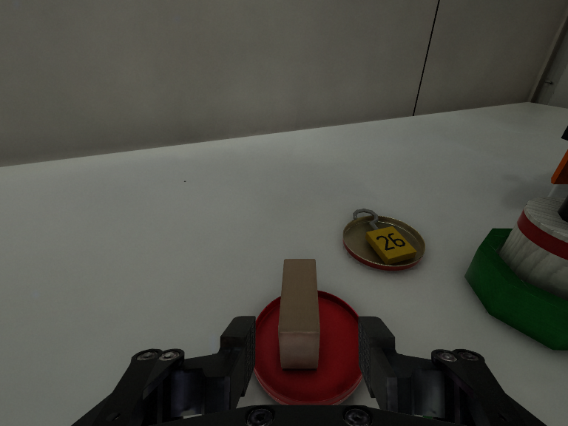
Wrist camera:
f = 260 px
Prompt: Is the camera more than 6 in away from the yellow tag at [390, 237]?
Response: yes

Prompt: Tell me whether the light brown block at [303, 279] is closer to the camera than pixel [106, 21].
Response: yes

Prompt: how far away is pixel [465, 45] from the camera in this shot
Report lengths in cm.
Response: ~54.5 cm

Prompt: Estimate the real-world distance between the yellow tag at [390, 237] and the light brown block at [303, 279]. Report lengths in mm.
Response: ~107 mm

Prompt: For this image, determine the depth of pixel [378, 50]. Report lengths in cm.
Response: ~48.5 cm

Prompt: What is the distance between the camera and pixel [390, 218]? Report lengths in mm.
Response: ~235 mm

